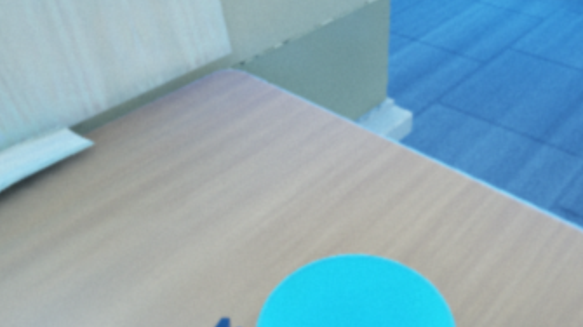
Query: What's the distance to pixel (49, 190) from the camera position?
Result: Roughly 0.252 m.
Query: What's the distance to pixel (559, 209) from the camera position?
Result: Roughly 1.323 m.
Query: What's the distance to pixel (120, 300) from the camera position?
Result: Roughly 0.200 m.
